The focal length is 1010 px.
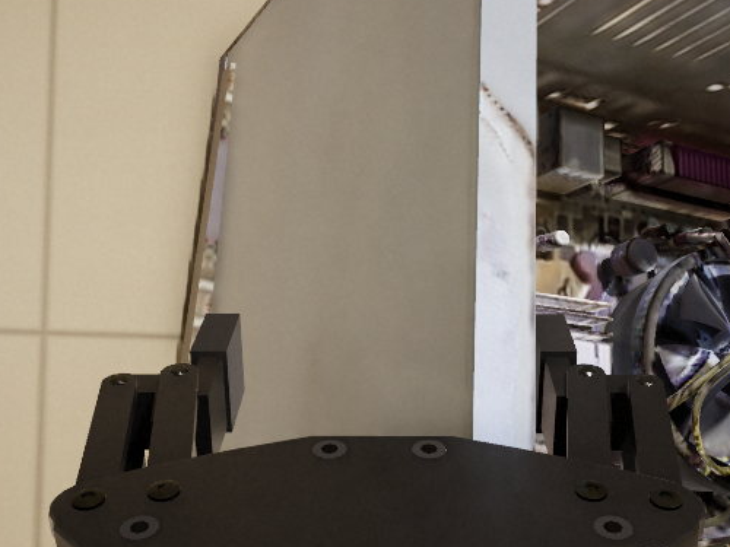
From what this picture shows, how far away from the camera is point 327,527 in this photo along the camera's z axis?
136 millimetres

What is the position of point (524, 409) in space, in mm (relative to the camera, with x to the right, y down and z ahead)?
(28, 24, 175)

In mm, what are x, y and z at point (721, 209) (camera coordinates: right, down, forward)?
(149, -27, 416)

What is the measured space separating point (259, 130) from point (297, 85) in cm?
3.0

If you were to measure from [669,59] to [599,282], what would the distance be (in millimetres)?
94

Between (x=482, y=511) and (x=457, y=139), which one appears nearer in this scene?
(x=482, y=511)

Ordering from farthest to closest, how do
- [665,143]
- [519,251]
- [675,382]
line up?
[665,143], [675,382], [519,251]

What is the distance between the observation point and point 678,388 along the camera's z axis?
1.149ft

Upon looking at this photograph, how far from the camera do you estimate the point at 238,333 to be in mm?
205

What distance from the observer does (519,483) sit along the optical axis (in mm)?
144

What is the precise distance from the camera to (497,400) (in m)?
0.17

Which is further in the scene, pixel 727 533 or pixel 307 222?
pixel 727 533

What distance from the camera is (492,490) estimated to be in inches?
5.62

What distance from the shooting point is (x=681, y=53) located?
1.108ft

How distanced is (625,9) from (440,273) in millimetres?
162

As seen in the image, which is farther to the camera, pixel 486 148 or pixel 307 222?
pixel 307 222

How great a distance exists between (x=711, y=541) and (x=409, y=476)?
21.9 centimetres

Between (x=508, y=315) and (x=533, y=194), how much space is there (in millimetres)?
24

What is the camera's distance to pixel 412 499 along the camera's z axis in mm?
141

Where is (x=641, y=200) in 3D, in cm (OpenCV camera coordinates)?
(11.2, -3.0, 40.7)

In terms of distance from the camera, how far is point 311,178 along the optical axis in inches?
10.25

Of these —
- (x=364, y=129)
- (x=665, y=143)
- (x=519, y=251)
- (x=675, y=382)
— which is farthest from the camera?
(x=665, y=143)

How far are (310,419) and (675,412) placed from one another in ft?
0.58
